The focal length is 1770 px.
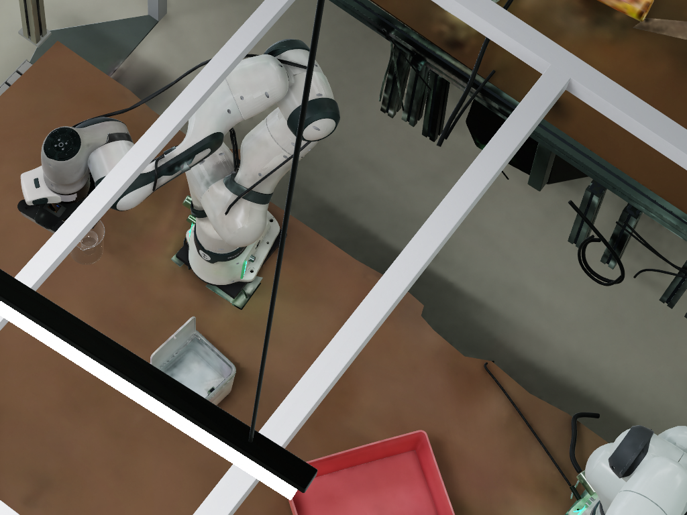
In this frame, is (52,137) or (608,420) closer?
(52,137)

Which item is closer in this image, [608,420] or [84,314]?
[84,314]

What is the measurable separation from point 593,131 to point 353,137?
94.9 cm

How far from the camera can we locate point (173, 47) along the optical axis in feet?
16.54

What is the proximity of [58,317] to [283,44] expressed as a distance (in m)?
1.78

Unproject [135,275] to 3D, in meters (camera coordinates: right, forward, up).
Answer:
(-0.467, 3.958, -0.041)

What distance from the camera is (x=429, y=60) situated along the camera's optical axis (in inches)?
167.47

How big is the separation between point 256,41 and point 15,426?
1.31 meters

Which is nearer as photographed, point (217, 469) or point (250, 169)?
point (250, 169)

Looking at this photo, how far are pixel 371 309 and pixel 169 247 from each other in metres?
1.42

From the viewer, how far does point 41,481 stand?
3748mm

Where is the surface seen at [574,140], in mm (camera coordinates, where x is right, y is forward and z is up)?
(549, 4198, 278)

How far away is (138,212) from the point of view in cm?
402.2

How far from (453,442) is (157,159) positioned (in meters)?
1.00

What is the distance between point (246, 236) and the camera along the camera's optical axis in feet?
11.82

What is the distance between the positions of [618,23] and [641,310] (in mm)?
889

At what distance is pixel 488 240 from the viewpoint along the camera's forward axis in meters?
4.89

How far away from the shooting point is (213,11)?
5.10 m

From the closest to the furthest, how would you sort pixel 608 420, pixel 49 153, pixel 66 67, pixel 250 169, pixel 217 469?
pixel 49 153
pixel 250 169
pixel 217 469
pixel 66 67
pixel 608 420

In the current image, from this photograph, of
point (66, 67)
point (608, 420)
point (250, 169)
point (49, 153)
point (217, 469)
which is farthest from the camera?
point (608, 420)

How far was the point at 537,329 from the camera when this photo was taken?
4797 mm

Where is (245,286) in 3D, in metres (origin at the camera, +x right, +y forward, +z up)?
(-0.220, 3.972, -0.066)

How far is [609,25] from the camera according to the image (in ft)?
14.27
